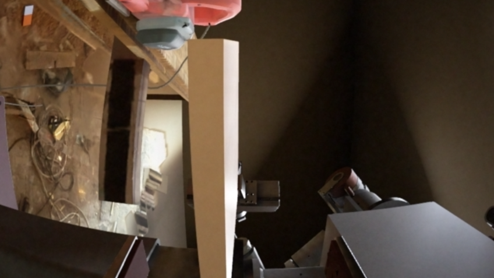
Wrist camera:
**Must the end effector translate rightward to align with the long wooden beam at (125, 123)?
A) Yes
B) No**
B

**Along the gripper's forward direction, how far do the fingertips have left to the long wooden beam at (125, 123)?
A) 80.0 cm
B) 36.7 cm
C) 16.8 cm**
B

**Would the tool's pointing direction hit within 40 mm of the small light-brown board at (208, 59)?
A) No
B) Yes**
A

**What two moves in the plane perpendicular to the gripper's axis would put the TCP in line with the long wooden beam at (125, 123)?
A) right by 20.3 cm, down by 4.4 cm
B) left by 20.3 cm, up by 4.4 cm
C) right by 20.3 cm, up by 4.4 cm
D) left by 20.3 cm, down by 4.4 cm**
D

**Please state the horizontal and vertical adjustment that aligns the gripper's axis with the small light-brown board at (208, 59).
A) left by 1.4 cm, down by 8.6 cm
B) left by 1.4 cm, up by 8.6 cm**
B

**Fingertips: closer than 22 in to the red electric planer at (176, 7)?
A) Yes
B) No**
A

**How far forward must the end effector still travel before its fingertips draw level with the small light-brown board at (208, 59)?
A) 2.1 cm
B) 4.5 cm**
B

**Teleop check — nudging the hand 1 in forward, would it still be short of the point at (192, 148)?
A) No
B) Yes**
B

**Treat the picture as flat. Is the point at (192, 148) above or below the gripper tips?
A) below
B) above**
B

